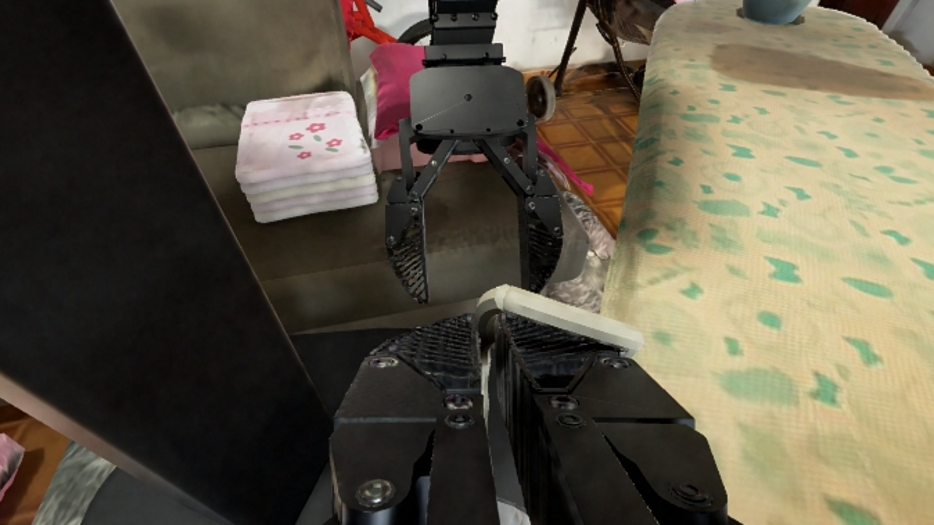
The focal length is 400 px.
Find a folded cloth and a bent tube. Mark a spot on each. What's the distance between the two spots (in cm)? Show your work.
Folded cloth: pixel (333, 194), depth ~ 84.4 cm
Bent tube: pixel (541, 305), depth ~ 8.5 cm
Offset in the image plane ~ 28.8 cm
Depth offset = 84.4 - 8.5 = 75.9 cm
Total distance = sqrt(offset in the image plane**2 + depth offset**2) = sqrt(28.8**2 + 75.9**2) = 81.2 cm
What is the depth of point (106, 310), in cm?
24.2
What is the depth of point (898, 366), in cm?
17.2
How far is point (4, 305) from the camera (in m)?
0.196
